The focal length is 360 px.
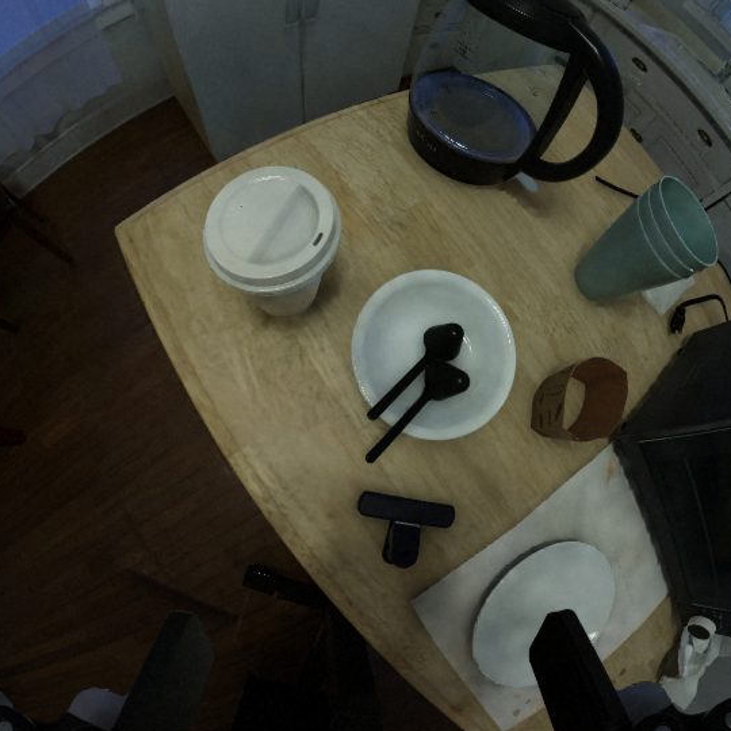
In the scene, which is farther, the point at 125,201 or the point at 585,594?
the point at 125,201

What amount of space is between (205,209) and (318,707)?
132.6 centimetres

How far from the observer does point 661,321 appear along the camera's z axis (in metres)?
0.372

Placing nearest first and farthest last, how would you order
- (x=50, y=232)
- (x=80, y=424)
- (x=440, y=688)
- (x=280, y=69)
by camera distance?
(x=440, y=688) → (x=280, y=69) → (x=80, y=424) → (x=50, y=232)

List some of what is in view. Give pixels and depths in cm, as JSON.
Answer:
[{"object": "black scoop", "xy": [444, 378], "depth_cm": 28.1}, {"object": "black chip clip", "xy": [378, 506], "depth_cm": 28.4}, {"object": "brown coffee sleeve", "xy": [613, 382], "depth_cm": 29.6}, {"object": "white lid", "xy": [290, 214], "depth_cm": 20.8}, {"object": "green cup", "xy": [623, 245], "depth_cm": 26.2}, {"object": "glass electric kettle", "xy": [471, 77], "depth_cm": 22.5}]

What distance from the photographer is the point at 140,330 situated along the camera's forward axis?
1.156 m

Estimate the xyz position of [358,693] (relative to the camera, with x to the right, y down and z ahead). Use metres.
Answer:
(-0.012, 0.647, 0.513)

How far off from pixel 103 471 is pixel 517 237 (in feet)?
4.668

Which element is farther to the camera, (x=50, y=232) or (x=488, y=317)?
(x=50, y=232)

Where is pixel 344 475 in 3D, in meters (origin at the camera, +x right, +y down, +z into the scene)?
(-0.017, 0.093, 0.297)

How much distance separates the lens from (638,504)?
12.73 inches

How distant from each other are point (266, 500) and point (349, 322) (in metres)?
0.170

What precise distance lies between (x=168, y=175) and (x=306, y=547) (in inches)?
63.21

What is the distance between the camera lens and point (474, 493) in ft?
1.006

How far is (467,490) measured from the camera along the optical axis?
30.6 cm

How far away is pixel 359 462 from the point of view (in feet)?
0.984

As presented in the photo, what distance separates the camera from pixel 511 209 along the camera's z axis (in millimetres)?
365

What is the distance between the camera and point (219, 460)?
1.120m
